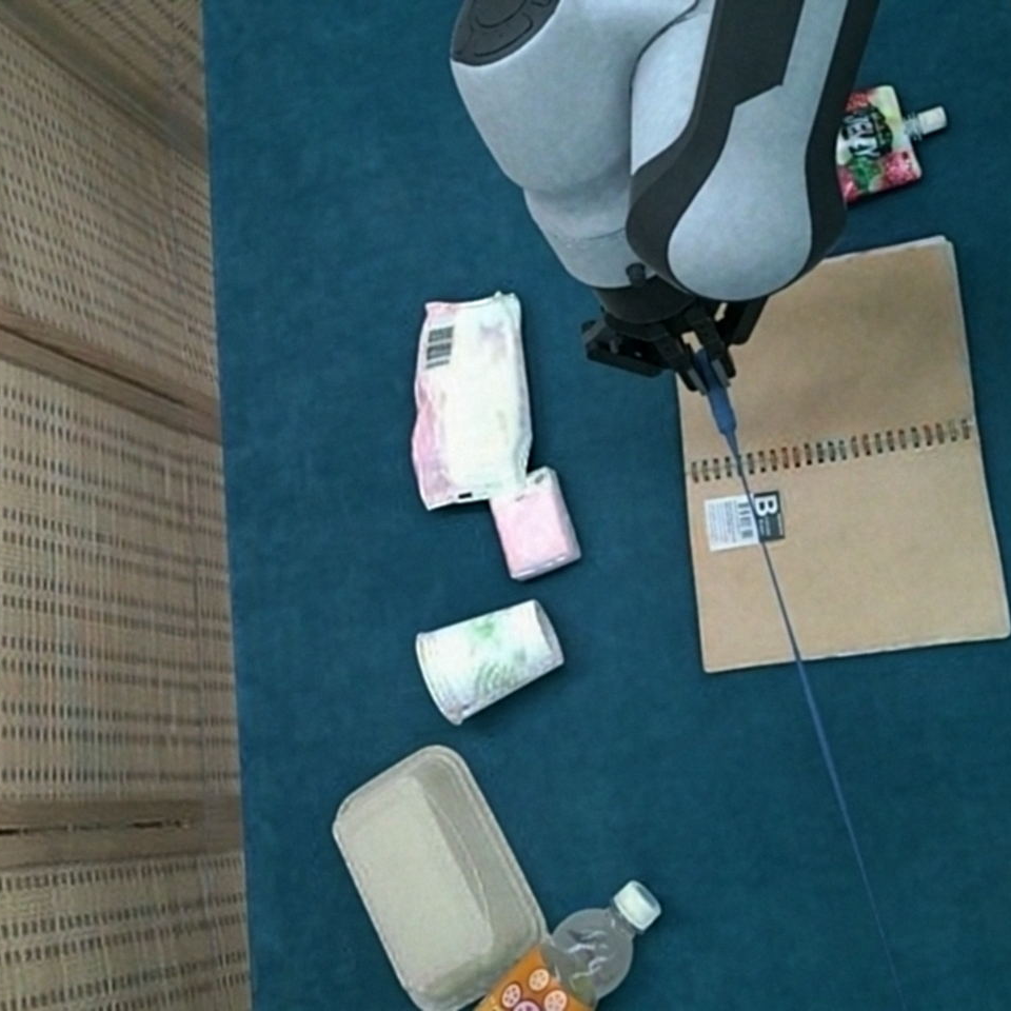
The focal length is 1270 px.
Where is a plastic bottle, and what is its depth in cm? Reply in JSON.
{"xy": [547, 982], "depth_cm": 87.1}
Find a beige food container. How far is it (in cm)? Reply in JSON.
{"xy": [462, 886], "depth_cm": 91.6}
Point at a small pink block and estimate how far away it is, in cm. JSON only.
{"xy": [529, 542], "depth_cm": 97.8}
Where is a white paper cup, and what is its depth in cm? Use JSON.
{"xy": [456, 674], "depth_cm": 93.3}
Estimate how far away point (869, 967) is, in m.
0.86
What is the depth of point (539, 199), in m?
0.68
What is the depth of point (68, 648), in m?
1.29
